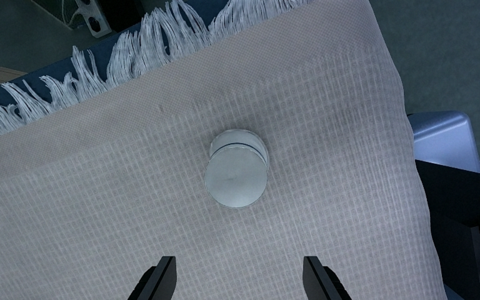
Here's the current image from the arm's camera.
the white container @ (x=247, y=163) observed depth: 14.2 centimeters.
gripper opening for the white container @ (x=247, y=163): 4.9 centimeters.
